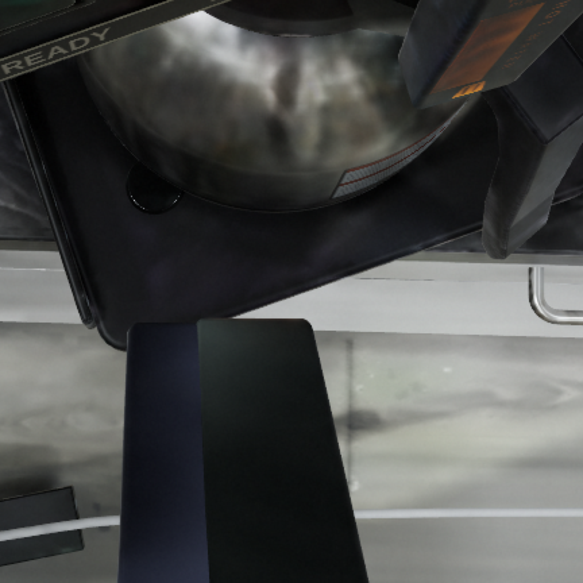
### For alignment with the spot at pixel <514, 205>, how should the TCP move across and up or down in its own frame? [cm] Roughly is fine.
Right 11 cm, down 10 cm

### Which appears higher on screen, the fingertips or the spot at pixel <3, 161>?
The spot at pixel <3, 161>

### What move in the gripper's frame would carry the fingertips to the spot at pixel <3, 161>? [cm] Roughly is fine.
Left 7 cm, down 14 cm, forward 40 cm

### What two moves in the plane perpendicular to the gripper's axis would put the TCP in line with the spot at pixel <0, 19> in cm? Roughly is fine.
Left 2 cm, up 1 cm

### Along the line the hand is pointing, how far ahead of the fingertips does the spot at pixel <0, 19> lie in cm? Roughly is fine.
6 cm

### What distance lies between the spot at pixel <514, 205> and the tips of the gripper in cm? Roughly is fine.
31 cm

